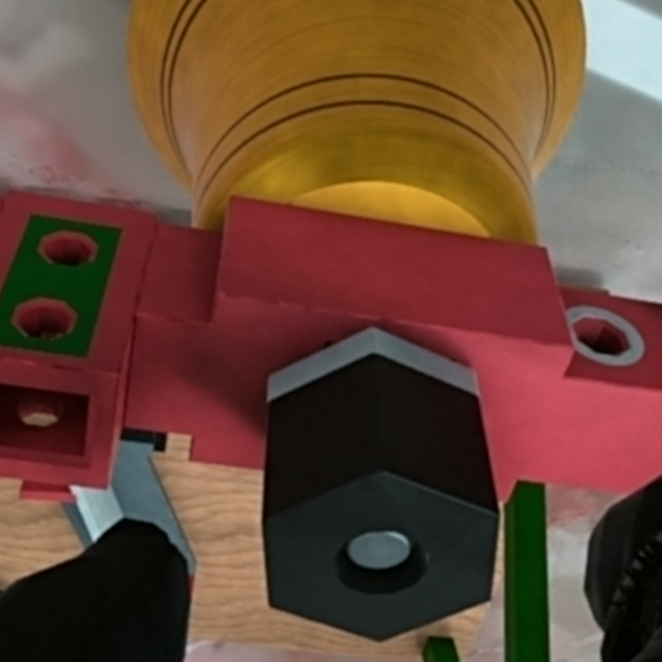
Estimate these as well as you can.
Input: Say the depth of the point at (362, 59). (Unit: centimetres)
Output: approx. 15 centimetres
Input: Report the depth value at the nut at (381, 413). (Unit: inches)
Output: approx. 5 inches
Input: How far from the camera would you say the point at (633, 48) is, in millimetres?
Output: approx. 265 millimetres
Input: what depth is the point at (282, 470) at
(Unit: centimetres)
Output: approx. 12 centimetres
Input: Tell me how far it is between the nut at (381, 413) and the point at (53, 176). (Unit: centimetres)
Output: approx. 20 centimetres
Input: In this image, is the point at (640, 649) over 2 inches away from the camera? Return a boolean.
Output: true
